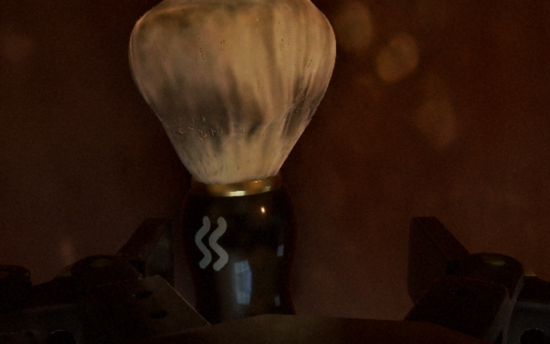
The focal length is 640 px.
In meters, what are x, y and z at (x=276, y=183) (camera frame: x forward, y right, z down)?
(0.180, 0.000, 0.003)

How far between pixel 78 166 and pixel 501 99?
0.443 feet

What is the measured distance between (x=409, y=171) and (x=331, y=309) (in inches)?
2.08

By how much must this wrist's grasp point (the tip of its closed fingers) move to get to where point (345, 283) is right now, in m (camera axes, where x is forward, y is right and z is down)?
(0.032, 0.019, 0.016)

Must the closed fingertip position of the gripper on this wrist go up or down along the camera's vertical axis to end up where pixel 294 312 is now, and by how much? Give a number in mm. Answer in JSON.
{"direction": "down", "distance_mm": 21}

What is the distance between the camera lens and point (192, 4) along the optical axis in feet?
0.501

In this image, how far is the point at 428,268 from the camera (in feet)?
0.499

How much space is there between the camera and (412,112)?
7.93 inches

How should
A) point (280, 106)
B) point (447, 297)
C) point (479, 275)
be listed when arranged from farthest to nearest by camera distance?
point (280, 106) > point (479, 275) > point (447, 297)

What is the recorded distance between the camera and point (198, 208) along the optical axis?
6.92 inches

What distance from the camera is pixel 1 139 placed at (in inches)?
7.83

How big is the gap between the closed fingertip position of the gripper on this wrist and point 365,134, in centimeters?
4.7

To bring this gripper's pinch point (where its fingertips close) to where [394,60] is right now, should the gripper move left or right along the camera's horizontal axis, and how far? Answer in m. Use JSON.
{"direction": "right", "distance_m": 0.033}

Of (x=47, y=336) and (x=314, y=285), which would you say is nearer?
(x=47, y=336)

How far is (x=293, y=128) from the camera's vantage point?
17.5 cm

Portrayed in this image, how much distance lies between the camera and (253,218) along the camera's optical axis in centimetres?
17.2

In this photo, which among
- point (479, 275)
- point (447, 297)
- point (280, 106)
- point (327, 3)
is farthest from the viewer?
point (327, 3)

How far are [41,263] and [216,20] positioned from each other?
10.7 cm

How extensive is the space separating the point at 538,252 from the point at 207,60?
131mm

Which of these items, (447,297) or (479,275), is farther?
(479,275)

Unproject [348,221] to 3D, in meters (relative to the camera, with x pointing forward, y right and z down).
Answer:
(0.208, 0.024, 0.016)

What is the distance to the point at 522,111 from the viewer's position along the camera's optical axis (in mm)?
202

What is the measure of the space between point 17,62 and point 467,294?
153 millimetres

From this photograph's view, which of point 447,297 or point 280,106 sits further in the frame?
point 280,106

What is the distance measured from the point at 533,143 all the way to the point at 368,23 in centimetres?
6.6

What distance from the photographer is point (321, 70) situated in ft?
0.566

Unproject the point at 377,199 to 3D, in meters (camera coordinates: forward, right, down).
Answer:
(0.207, 0.033, 0.009)
